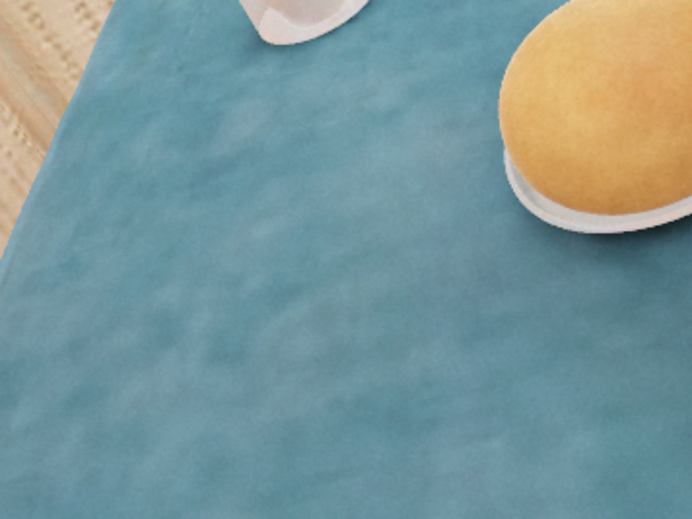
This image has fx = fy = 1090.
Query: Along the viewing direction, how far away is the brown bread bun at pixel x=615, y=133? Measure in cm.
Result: 28.6 cm.
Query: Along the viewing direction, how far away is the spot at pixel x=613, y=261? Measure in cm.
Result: 30.4 cm.
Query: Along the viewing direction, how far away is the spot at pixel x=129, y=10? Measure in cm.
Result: 57.9 cm.
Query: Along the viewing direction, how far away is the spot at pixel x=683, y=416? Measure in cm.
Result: 26.0 cm.
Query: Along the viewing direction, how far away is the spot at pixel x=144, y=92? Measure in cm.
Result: 50.4 cm.
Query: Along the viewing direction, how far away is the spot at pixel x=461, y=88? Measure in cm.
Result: 39.5 cm.
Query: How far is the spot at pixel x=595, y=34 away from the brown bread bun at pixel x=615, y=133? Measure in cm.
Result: 3.0 cm.
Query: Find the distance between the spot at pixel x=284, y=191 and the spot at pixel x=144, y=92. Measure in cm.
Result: 13.7 cm.
